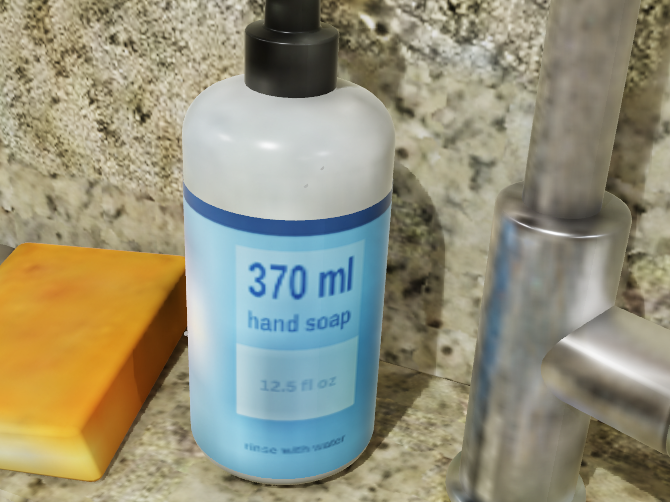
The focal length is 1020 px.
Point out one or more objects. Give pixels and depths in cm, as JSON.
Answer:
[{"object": "water faucet spout", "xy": [585, 123], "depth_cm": 26.6}, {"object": "orange sponge", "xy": [115, 317], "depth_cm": 37.6}, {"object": "soap bottle", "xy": [286, 200], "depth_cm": 28.3}]

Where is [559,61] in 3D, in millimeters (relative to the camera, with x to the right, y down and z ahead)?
(58, -49, 262)

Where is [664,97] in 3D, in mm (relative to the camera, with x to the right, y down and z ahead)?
(102, -48, 316)

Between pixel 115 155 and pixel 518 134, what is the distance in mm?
168

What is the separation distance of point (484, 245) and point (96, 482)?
15.6 cm

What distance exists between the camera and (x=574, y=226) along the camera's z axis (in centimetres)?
27.4

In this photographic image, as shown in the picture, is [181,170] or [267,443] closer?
[267,443]

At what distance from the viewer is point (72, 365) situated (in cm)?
35.1

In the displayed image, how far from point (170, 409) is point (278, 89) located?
13.9 centimetres

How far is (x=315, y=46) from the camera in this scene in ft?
0.931

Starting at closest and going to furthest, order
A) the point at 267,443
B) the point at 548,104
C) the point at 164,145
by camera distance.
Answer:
the point at 548,104
the point at 267,443
the point at 164,145

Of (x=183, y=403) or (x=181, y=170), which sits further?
(x=181, y=170)

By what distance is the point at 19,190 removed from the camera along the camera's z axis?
1.465ft

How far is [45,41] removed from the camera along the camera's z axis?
407 mm

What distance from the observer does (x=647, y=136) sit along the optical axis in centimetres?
32.3

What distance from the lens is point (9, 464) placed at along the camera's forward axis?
0.332 metres

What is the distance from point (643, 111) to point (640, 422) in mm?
104

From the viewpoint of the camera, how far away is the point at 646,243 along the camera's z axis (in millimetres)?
337
